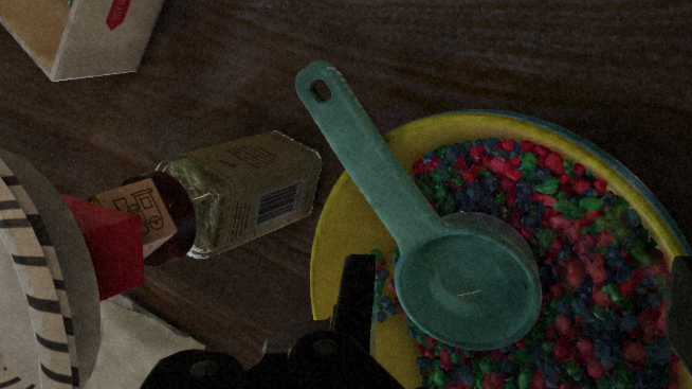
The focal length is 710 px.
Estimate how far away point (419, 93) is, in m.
0.366
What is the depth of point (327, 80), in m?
0.284
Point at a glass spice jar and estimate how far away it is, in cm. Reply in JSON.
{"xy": [265, 197], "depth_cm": 37.2}
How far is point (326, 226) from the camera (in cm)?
31.8
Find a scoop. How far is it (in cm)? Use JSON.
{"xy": [447, 261], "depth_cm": 32.9}
